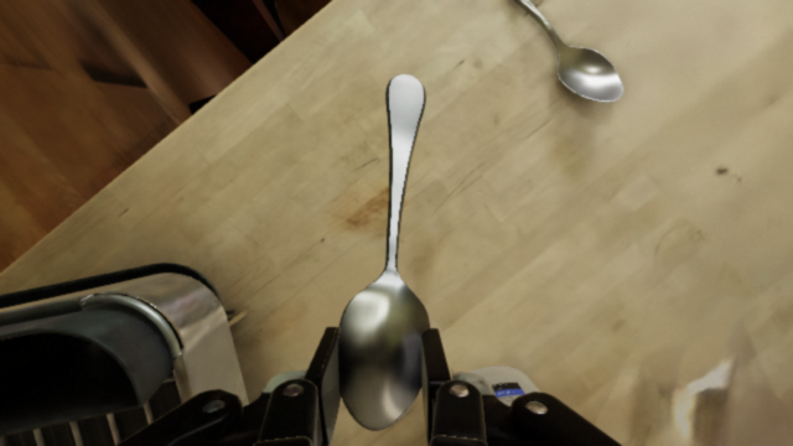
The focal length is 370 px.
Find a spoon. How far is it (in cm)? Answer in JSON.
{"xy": [394, 368], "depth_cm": 12.9}
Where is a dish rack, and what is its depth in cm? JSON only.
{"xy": [197, 312], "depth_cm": 25.7}
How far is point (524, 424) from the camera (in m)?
0.086
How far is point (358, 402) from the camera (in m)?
0.128
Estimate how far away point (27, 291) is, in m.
0.293
